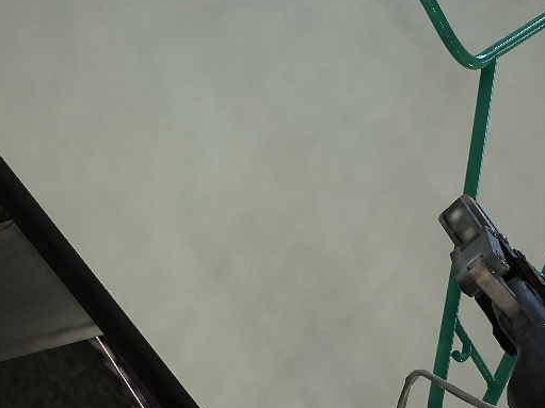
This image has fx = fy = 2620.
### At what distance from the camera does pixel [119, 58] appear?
In this image, the depth of pixel [119, 58] is roughly 1.4 metres.

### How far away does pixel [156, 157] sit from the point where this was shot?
From the lens, pixel [156, 157] is about 1.5 metres away.

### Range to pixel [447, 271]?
The scene depth at pixel [447, 271] is 1.6 metres.

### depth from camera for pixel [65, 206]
In this image, the depth of pixel [65, 206] is roughly 1.4 metres.

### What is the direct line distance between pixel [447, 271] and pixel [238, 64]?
The actual distance between pixel [447, 271] and pixel [238, 64] is close to 0.2 metres.

